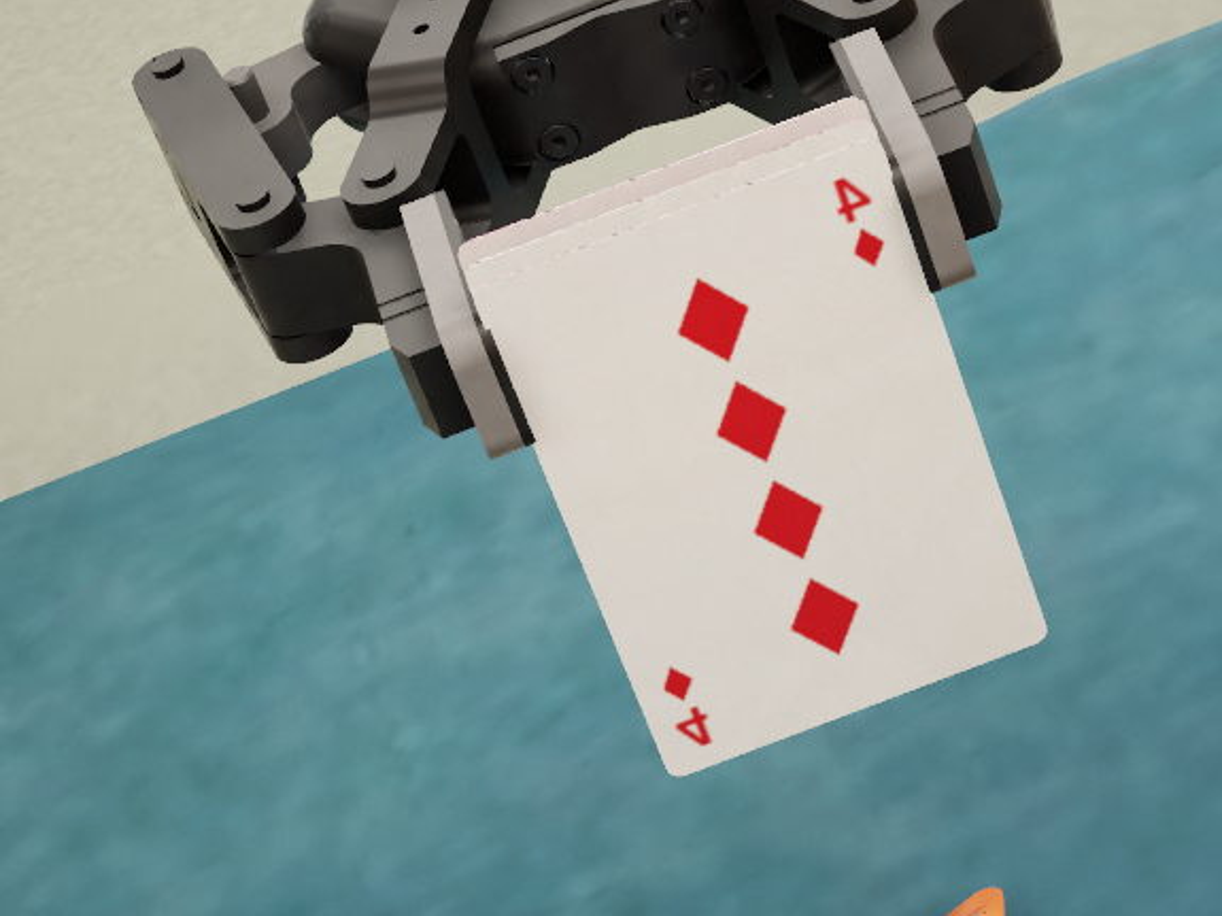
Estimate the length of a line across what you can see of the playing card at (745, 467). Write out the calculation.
Real size ≈ 5.7 cm
Edges: (569, 534), (964, 386)
Apparent size = √((964 - 569)² + (534 - 386)²) = 422 px
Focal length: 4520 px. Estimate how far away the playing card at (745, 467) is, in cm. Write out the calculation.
Depth = focal length × real size / apparent size = 4520 × 5.7 / 422 = 61.1 cm
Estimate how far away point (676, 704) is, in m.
0.629
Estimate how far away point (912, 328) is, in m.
0.604
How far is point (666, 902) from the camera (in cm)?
87.4
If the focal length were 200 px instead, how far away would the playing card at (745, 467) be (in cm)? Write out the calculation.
Depth = focal length × real size / apparent size = 200 × 5.7 / 422 = 2.7 cm
